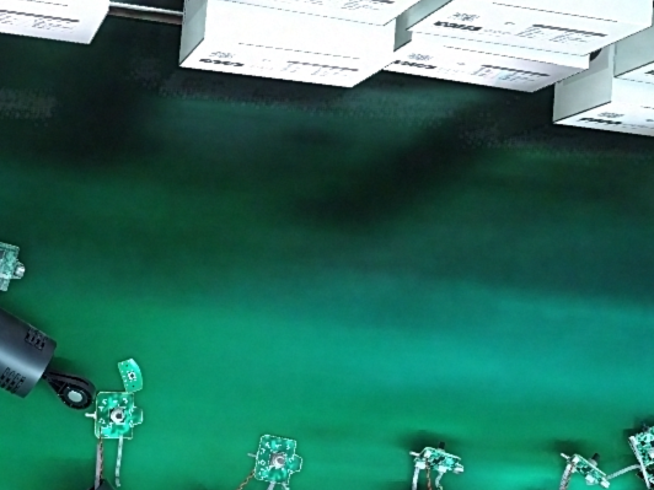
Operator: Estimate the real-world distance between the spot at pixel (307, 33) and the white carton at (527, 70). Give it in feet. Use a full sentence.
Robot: From the spot at pixel (307, 33) to the white carton at (527, 70) it is 0.7 ft.
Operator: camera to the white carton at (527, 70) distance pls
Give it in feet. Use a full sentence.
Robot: The camera sees the white carton at (527, 70) at a depth of 4.2 ft.
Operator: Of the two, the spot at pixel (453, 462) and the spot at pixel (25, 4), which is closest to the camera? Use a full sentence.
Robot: Out of the spot at pixel (453, 462) and the spot at pixel (25, 4), closest to the camera is the spot at pixel (25, 4).
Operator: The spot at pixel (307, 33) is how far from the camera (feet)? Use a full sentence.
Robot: The range from the camera to the spot at pixel (307, 33) is 3.9 ft.
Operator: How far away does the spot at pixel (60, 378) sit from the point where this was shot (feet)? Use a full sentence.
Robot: The spot at pixel (60, 378) sits 3.9 ft from the camera.
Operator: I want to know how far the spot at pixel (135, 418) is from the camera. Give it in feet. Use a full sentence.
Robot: The z-distance from the camera to the spot at pixel (135, 418) is 4.1 ft.
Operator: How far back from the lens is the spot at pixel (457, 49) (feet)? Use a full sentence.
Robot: Relative to the camera, the spot at pixel (457, 49) sits at a depth of 4.0 ft.
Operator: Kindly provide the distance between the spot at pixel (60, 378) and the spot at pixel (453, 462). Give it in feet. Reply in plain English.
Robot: Straight-line distance, the spot at pixel (60, 378) to the spot at pixel (453, 462): 1.1 ft.
